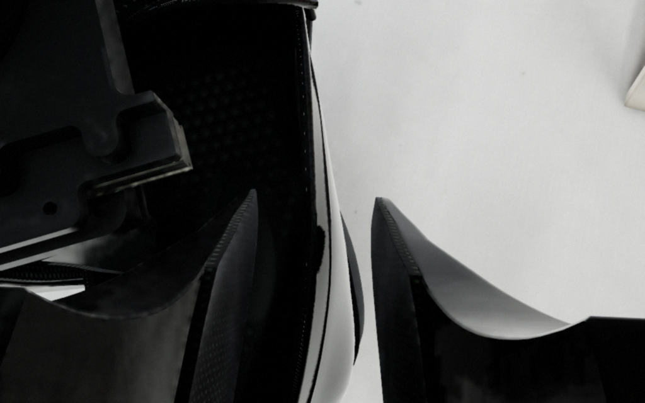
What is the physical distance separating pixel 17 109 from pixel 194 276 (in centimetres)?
4.1

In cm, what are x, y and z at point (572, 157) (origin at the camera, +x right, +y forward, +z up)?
(15.6, 32.9, 2.8)

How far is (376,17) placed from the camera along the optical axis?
39.8 cm

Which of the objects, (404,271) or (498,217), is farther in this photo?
(498,217)

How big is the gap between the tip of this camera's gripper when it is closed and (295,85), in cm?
7.3

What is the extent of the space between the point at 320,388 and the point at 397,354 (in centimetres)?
3.8

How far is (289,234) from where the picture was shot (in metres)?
0.196

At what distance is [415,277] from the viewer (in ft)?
0.302

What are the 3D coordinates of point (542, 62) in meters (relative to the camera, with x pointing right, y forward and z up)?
(0.151, 0.362, 0.096)

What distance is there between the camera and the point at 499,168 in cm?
33.2

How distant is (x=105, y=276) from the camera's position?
0.494 feet

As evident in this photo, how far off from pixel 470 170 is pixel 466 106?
0.160 ft

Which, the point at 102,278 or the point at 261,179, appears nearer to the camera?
the point at 102,278

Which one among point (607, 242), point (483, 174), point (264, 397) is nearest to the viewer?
point (264, 397)

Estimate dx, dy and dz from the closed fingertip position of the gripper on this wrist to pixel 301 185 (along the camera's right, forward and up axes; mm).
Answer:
(-6, 55, 3)

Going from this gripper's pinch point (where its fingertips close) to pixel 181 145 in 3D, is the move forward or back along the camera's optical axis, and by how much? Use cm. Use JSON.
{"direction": "back", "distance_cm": 4.7}

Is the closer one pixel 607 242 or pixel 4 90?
pixel 4 90

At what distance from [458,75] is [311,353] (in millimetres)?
286

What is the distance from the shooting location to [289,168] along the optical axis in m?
0.200

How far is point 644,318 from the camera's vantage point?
36 millimetres

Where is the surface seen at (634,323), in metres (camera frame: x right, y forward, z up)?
(0.021, 0.036, -0.008)

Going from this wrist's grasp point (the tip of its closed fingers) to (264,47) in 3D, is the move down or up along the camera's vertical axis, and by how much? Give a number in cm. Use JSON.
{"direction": "up", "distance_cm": 5.9}

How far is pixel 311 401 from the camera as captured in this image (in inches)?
5.20

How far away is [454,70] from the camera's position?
1.209 feet

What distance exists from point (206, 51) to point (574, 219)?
229mm

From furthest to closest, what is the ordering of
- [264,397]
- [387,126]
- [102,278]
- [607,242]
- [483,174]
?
[387,126] > [483,174] > [607,242] > [264,397] > [102,278]

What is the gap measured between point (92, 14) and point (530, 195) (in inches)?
11.25
